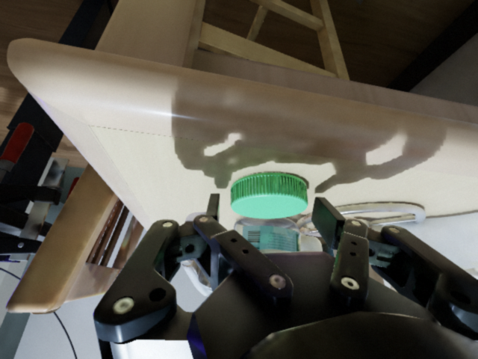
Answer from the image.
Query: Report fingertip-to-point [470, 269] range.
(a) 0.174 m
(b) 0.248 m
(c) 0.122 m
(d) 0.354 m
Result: (d)
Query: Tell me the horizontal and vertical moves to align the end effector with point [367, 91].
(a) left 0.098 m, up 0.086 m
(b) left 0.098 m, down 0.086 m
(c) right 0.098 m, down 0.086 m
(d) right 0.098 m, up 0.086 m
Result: (d)
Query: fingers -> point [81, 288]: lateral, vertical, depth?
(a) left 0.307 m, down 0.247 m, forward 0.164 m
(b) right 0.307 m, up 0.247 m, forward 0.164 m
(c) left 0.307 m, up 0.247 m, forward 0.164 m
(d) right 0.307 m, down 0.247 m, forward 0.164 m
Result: (a)
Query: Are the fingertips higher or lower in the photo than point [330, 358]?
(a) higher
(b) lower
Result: (a)
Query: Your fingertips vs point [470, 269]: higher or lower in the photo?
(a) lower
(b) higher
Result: (b)
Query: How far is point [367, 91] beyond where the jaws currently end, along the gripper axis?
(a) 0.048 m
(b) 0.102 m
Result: (a)
